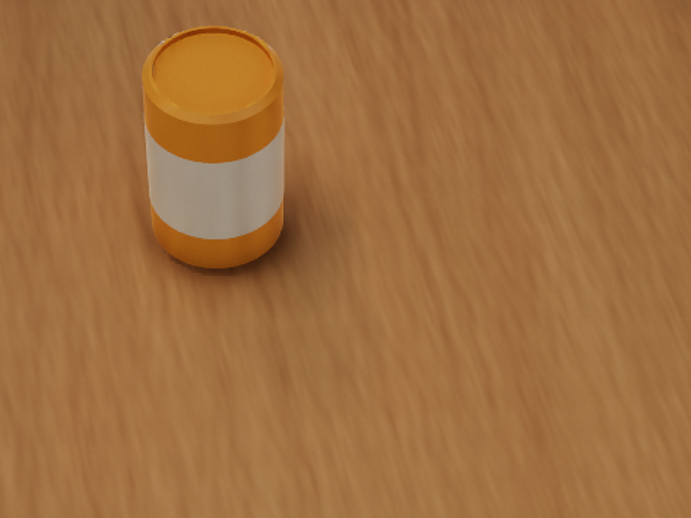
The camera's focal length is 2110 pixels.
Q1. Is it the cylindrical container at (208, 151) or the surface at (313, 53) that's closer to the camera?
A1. the cylindrical container at (208, 151)

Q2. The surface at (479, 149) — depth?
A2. 70.4 centimetres

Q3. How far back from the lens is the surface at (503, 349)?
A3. 64.8 centimetres

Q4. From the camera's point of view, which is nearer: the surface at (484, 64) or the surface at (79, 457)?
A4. the surface at (79, 457)

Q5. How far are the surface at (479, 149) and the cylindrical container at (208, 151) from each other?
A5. 11.7 centimetres

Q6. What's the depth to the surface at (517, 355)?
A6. 64.6 centimetres

